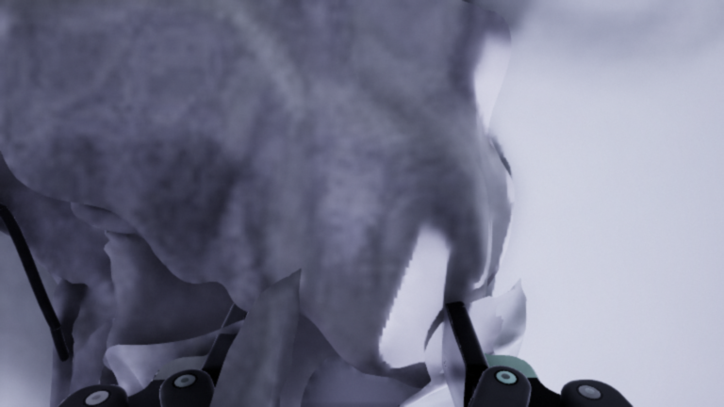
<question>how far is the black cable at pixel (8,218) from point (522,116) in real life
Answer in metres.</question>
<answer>0.205 m</answer>
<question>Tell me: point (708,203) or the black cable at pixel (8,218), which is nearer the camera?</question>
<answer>the black cable at pixel (8,218)</answer>
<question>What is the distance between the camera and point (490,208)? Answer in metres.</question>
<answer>0.194 m</answer>
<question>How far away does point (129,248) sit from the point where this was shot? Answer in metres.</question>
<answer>0.156 m</answer>
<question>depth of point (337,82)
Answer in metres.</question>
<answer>0.145 m</answer>
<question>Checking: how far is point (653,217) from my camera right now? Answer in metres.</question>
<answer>0.219 m</answer>
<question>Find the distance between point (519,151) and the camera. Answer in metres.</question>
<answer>0.209 m</answer>
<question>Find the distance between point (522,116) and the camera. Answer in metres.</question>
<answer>0.204 m</answer>
